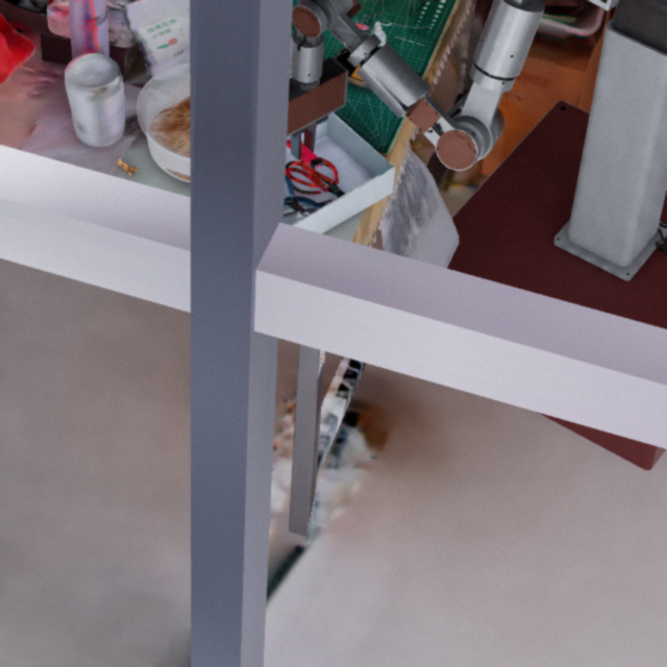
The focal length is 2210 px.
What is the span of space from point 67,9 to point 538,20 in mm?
921

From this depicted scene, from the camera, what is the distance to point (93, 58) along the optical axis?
389.5 cm

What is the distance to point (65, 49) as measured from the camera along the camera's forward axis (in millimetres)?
4060

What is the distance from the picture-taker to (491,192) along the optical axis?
14.844 ft

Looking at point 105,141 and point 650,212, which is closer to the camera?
point 105,141

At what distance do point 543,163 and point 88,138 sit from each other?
108.7cm

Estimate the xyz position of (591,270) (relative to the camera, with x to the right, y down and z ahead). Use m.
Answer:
(0.513, -0.125, 4.395)

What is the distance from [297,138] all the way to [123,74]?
0.448m

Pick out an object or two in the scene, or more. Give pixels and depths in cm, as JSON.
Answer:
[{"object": "purple thermos", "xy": [82, 30], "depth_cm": 390.6}]

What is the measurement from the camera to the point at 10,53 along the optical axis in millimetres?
3975

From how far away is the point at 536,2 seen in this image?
3.571 meters

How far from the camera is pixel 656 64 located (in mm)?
3993

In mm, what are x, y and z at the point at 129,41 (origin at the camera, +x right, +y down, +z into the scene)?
(-370, -530, 4011)

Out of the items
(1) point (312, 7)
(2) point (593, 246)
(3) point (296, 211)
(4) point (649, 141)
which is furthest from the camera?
(2) point (593, 246)

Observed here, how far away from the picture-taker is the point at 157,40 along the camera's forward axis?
4009mm

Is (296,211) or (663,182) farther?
(663,182)

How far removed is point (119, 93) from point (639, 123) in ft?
3.187

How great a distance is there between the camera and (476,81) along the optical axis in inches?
142.43
